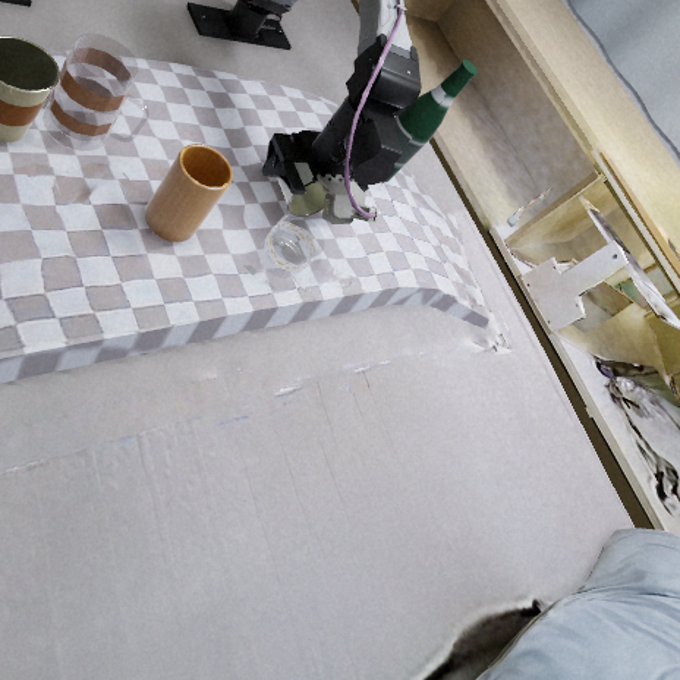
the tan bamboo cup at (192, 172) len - 137 millimetres
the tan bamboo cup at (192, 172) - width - 69 millimetres
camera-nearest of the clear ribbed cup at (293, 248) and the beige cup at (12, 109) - the beige cup
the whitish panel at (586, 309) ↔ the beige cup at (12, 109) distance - 1053 millimetres
